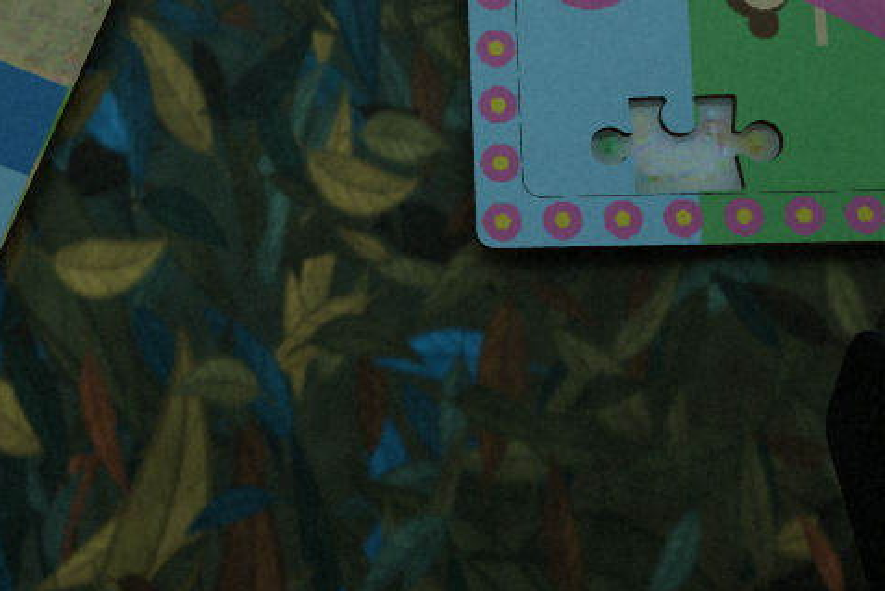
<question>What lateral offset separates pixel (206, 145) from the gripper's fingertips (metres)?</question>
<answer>0.025m to the left</answer>
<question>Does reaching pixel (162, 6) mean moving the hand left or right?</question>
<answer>Left</answer>
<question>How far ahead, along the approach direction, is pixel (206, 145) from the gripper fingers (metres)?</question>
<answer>Approx. 0.237m</answer>
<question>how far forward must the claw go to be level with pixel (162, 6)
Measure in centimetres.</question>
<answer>Approx. 26.6cm</answer>
